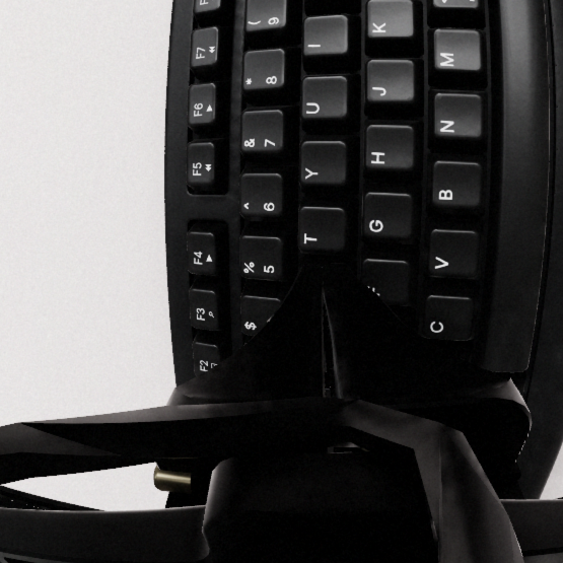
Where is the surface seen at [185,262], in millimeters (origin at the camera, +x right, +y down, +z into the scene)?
(-33, -6, 150)

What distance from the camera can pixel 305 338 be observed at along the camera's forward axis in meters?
0.086

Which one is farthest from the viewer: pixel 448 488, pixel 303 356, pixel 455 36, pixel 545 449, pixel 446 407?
pixel 545 449

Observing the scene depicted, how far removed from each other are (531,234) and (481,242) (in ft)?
0.048

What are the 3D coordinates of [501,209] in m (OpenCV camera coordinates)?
(0.060, -0.019, 0.108)

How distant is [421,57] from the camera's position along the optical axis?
0.113 m

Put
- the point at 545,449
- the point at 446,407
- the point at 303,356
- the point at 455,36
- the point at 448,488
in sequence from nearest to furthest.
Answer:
the point at 448,488, the point at 446,407, the point at 303,356, the point at 455,36, the point at 545,449

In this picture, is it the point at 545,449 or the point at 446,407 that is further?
the point at 545,449

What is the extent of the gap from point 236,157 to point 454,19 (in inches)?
3.13

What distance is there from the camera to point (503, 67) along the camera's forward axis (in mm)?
99

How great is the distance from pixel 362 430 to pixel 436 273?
0.094 meters

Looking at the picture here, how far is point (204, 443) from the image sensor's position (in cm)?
3.2

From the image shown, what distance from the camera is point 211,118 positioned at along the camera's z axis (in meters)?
0.129

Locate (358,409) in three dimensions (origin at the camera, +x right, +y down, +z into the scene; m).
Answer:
(0.006, 0.011, 0.035)

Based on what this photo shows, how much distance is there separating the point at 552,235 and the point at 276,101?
93 mm

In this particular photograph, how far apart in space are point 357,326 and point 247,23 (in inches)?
3.79

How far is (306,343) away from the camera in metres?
0.084

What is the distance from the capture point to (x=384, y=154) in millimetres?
115

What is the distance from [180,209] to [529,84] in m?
0.116

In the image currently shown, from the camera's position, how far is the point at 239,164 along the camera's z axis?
136mm

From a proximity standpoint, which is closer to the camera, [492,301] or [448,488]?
[448,488]

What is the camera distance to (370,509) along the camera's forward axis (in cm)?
2.9

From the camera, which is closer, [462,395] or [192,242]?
[462,395]
